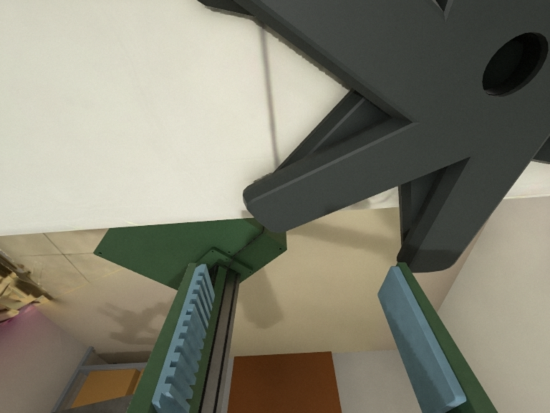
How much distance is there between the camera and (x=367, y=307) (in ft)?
5.082

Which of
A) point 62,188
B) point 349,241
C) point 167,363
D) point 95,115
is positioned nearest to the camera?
point 167,363

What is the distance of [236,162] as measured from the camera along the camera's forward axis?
0.137 meters

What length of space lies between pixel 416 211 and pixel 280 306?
154.7 cm

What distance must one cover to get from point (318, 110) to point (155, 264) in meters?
0.947

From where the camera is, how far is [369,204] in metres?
0.156

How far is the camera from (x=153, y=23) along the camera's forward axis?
0.098 m

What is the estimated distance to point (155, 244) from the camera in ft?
2.696

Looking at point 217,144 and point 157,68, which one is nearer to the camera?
point 157,68

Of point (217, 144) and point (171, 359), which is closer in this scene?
point (171, 359)

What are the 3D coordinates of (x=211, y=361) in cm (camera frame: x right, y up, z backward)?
(-17.3, -42.2, -63.1)

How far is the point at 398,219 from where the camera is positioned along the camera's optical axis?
107.4cm

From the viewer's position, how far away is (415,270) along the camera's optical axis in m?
0.161

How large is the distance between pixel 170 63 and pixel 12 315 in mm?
1787

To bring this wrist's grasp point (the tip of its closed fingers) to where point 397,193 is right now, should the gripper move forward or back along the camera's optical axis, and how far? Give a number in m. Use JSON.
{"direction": "forward", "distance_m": 0.044}

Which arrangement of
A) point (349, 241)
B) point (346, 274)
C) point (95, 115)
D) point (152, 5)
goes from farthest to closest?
point (346, 274), point (349, 241), point (95, 115), point (152, 5)

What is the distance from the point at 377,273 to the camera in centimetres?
132.3

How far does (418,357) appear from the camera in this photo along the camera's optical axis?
8.1 centimetres

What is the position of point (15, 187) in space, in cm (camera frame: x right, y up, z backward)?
(-16.7, 1.2, -14.9)

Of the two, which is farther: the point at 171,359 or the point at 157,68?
the point at 157,68

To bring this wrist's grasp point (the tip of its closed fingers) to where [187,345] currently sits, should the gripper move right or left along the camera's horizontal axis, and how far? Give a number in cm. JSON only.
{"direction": "left", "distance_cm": 3.9}

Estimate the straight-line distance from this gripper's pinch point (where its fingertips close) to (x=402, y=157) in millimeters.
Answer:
76

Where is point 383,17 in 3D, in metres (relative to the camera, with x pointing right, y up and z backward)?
(0.037, 0.064, -0.078)

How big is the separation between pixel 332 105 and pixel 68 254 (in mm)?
1617

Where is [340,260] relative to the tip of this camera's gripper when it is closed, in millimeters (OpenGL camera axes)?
(345, -259, -1149)

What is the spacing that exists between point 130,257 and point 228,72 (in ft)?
3.113

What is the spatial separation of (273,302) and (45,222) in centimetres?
149.1
